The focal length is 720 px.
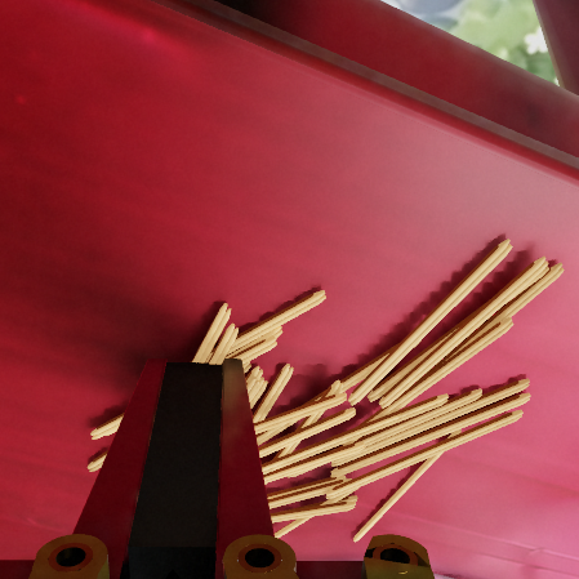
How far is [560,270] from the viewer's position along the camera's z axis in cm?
16.2

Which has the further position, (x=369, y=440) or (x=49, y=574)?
(x=369, y=440)

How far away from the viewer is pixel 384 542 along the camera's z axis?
0.100 m

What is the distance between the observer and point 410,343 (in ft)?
0.557

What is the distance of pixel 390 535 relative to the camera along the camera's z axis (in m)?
0.102

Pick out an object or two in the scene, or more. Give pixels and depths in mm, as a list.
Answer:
- light-tan wooden stick [467, 330]: 169 mm

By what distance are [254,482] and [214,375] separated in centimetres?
4.5

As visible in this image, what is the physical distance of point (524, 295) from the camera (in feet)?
0.542

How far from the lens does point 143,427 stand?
0.450ft

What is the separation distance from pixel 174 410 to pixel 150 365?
2.2cm

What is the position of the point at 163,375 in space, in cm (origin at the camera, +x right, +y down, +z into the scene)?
(-2.9, 2.0, 16.0)

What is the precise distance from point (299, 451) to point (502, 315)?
63 millimetres

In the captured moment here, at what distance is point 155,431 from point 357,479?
0.081 metres

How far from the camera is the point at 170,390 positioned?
6.09 inches

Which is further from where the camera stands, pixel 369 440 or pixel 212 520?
pixel 369 440

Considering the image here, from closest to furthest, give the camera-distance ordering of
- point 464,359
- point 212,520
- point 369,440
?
1. point 212,520
2. point 464,359
3. point 369,440

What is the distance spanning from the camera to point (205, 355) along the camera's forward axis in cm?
16.8

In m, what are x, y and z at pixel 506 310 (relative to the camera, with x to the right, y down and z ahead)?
(0.049, 0.005, 0.168)
